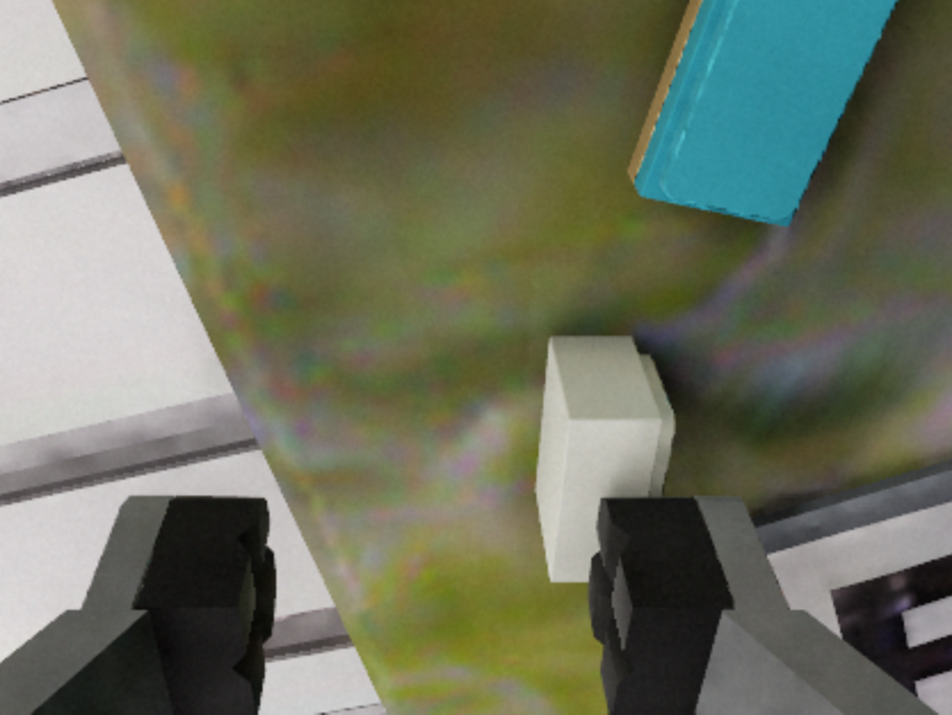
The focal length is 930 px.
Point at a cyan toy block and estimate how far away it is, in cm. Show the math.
Location: (777, 124)
Edges: (683, 56), (841, 116)
Span in pixels = sqrt((841 - 683)^2 + (116 - 56)^2) = 169 px
Actual span ≈ 1.5 cm
Depth = focal length * actual span / span in pixels = 930 * 1.5 / 169 = 8.3 cm
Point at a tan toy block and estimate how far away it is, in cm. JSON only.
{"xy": [697, 3], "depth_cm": 8.5}
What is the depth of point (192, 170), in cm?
9.6
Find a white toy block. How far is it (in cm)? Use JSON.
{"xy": [619, 419], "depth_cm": 9.4}
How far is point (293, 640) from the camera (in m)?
0.149
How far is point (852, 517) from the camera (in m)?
0.121
